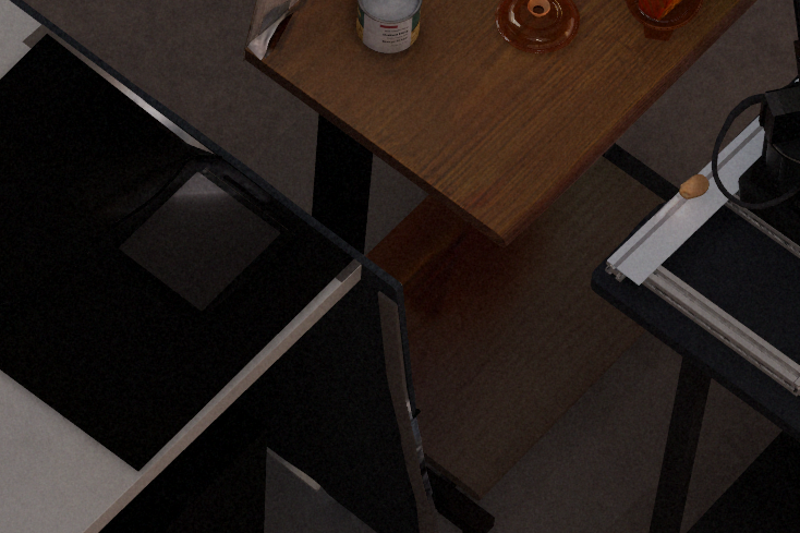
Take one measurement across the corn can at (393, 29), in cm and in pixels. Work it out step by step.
True size ≈ 6.4 cm
Endpoints: (356, 26), (418, 32)
Apparent size = √((418 − 356)² + (32 − 26)²) = 62 px
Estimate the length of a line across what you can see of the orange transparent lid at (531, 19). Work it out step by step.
True size ≈ 8.8 cm
Endpoints: (494, 19), (579, 19)
Apparent size = 579 − 494 = 85 px
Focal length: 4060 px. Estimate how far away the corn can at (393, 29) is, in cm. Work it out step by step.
Depth = focal length × true size ÷ apparent size = 4060 × 6.4 ÷ 62 = 419.1 cm
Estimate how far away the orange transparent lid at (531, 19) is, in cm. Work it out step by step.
Depth = focal length × true size ÷ apparent size = 4060 × 8.8 ÷ 85 = 420.3 cm
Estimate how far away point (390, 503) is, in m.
4.529
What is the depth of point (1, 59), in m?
4.153
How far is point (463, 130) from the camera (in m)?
4.123
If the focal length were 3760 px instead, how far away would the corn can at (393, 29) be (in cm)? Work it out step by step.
Depth = focal length × true size ÷ apparent size = 3760 × 6.4 ÷ 62 = 388.1 cm
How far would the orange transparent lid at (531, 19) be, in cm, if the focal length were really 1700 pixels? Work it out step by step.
Depth = focal length × true size ÷ apparent size = 1700 × 8.8 ÷ 85 = 176.0 cm
